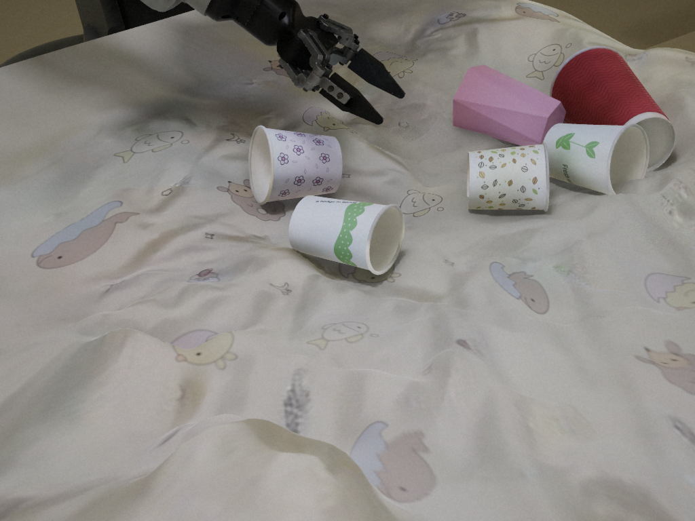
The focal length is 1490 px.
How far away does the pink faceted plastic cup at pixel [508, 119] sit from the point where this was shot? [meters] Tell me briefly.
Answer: 1.47 m or so.
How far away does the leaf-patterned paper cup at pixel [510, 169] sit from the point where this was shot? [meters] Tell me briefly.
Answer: 1.35 m or so.
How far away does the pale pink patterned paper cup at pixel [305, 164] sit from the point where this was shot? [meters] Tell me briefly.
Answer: 1.36 m or so.
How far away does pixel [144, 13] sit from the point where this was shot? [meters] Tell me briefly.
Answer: 2.08 m or so.
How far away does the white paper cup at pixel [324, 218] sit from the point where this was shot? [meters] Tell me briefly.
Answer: 1.26 m or so.
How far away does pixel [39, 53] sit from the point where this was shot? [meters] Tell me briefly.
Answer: 2.26 m or so.
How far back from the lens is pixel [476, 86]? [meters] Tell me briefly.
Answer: Close to 1.49 m.
